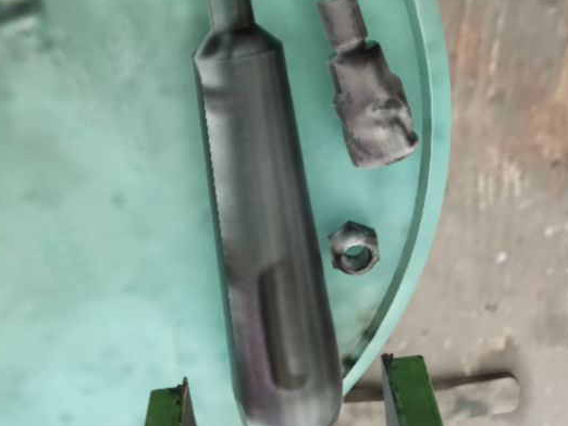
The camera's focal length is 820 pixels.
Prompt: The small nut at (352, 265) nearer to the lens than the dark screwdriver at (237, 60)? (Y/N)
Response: N

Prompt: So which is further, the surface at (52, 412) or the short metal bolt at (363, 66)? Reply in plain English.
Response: The surface at (52, 412) is the farther one.

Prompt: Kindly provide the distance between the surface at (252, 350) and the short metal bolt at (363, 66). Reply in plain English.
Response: About 59 mm.

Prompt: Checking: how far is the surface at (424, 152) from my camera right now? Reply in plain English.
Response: The depth is 166 mm.

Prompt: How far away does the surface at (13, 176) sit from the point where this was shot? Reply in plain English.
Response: The depth is 163 mm.

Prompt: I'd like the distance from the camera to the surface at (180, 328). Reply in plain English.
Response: Its depth is about 179 mm.

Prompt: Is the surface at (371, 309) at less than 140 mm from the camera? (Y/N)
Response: N

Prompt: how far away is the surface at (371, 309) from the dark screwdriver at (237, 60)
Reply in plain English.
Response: Approximately 68 mm.

